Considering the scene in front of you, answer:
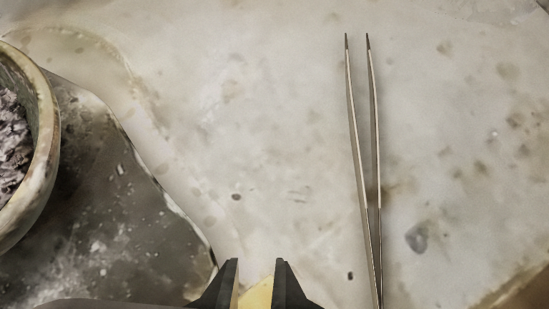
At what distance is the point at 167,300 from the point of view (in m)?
0.193

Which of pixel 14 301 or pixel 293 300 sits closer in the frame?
pixel 293 300

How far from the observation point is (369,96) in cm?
25.7

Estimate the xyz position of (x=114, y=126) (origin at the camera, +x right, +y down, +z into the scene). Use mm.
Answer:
(-73, -13, 224)

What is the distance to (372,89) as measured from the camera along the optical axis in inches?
9.94

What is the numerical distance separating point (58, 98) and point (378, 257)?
163 mm

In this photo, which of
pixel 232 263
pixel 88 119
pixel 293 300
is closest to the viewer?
pixel 293 300

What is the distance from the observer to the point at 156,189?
0.211 m

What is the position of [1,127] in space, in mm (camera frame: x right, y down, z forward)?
(-107, -10, 193)

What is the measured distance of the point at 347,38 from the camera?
266 mm

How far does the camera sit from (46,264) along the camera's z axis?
19.7cm

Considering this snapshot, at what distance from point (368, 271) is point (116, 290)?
109mm

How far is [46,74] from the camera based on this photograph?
0.764 feet

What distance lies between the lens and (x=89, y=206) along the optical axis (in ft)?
0.679

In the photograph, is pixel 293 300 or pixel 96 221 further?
pixel 96 221

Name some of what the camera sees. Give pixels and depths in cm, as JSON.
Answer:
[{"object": "steel tweezers", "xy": [377, 276], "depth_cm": 22.1}, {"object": "ceramic bowl", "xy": [21, 204], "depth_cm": 16.3}]

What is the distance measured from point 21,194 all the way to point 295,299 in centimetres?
9.8

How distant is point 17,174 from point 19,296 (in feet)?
0.156
